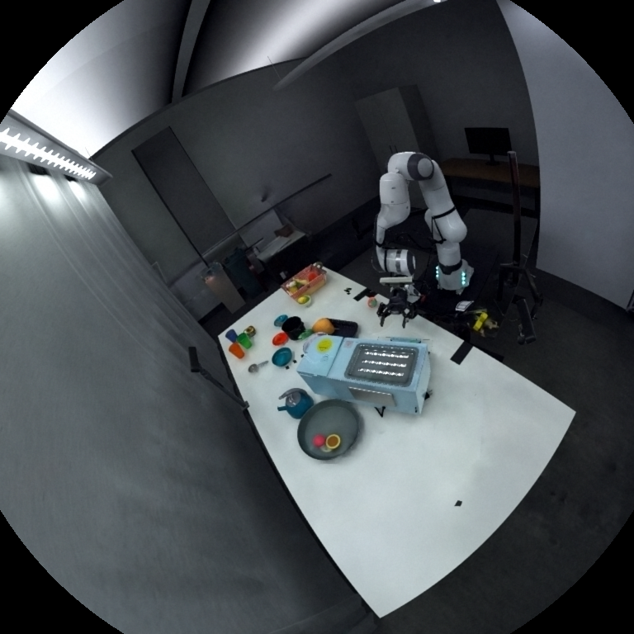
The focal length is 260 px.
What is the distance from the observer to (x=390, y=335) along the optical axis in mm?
1134

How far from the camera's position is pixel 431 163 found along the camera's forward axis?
70.9 cm

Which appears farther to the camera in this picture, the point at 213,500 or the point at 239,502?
the point at 239,502

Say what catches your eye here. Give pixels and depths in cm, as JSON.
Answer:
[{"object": "teal toy kettle", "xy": [298, 414], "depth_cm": 99.0}, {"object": "picnic basket", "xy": [305, 275], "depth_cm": 171.0}, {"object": "black container", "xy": [293, 325], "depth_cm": 142.8}, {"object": "gray metal tray", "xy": [401, 361], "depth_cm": 78.8}, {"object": "gray round dish", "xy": [337, 422], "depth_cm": 93.3}, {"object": "light blue toaster oven", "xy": [319, 360], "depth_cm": 92.4}]

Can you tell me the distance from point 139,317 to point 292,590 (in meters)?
1.656

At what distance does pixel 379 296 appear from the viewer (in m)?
1.352

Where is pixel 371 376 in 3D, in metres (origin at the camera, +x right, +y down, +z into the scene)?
(0.178, 0.191, 0.800)

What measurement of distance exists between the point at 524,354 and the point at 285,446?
1.725m

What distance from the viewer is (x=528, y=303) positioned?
1661 mm

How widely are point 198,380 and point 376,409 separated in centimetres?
128.1

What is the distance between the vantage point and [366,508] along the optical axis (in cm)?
65.2

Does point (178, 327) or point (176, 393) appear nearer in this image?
point (176, 393)

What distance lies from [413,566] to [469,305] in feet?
3.667

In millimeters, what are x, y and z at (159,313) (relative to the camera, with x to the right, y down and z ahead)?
(-1228, -29, 1739)

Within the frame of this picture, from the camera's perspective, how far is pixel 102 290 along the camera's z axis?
102.0 cm

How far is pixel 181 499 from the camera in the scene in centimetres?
61.8

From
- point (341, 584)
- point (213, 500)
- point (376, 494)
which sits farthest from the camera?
point (341, 584)

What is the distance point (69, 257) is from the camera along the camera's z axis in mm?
805
